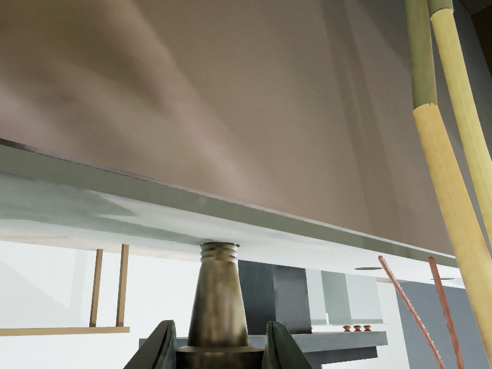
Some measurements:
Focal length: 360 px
**Question:** Can you tell me the distance from the gripper's fingers to the pale yellow insulated sleeves near x=485, y=295?
**Answer:** Approximately 7.5 cm.

